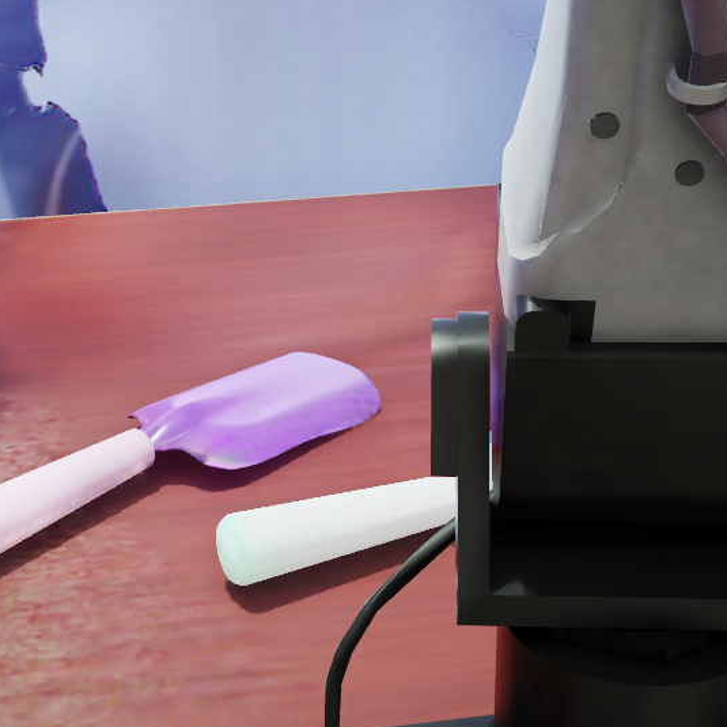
For this image, determine the depth of the pale blue utensil located at (x=317, y=541). Answer: 49.7 centimetres
What's the distance from my viewpoint to the point at (x=707, y=84)? Answer: 25.5 centimetres
Out of the purple pink scoop located at (x=295, y=402) and the point at (x=707, y=261), which one is the farther away? Answer: The purple pink scoop located at (x=295, y=402)
Between the point at (x=593, y=155) and the point at (x=548, y=479), how much farther out is the latter? Answer: 4.6 centimetres
whats closer to the camera the point at (x=525, y=311) or the point at (x=493, y=487) Answer: The point at (x=525, y=311)
